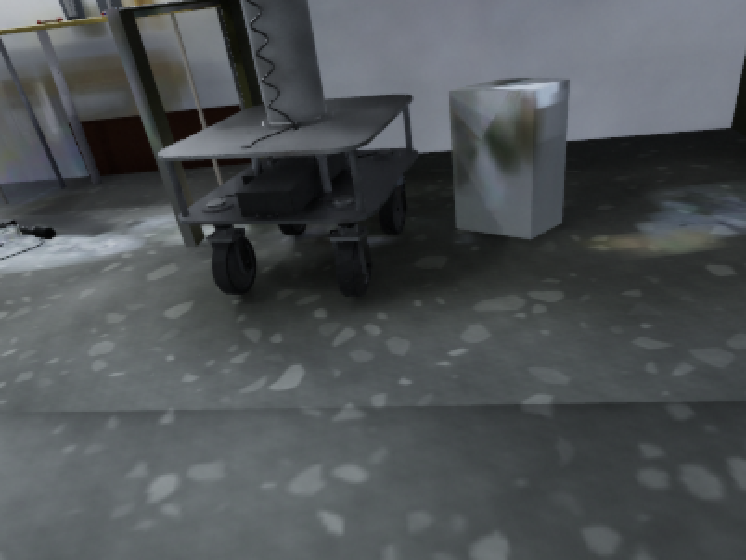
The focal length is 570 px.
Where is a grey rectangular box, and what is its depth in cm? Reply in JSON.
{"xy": [529, 160], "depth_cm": 161.0}
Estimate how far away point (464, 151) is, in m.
1.710
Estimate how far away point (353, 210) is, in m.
1.356
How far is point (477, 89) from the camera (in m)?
1.596
